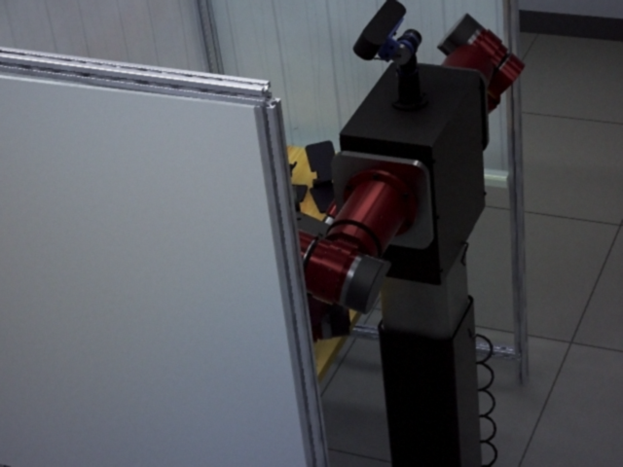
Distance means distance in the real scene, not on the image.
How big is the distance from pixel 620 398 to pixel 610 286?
1.631 ft

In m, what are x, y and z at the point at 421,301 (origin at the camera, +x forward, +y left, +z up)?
(2.959, -0.223, -0.136)

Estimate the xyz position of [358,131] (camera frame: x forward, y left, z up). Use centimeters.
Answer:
(271.5, -8.7, 18.8)

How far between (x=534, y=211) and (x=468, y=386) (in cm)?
164.6

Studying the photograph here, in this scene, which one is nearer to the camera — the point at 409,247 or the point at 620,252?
the point at 409,247

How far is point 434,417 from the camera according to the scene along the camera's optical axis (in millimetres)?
3122

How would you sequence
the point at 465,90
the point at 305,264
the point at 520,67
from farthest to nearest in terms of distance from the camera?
the point at 520,67, the point at 465,90, the point at 305,264

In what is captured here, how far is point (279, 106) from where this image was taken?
2.23 meters

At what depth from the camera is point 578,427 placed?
12.693ft

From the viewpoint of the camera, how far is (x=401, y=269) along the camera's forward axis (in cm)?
284.2

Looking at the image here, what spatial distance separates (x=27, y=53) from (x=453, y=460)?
135.1cm

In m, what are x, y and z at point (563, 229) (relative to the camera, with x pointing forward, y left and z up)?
(4.612, -0.790, 0.014)

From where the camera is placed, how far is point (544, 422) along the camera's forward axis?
389.8 centimetres

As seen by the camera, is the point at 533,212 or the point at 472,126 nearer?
the point at 472,126

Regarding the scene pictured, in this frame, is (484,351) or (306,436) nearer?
(306,436)

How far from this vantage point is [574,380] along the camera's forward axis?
13.194 ft

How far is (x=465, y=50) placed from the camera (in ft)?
10.05

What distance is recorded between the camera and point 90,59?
7.682 feet

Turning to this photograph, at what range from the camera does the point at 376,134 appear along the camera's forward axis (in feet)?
8.86

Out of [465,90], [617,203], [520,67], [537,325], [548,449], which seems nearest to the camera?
[465,90]

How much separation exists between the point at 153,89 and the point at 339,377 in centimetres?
197.7

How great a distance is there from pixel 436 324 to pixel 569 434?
40.47 inches

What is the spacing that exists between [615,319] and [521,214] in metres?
0.69
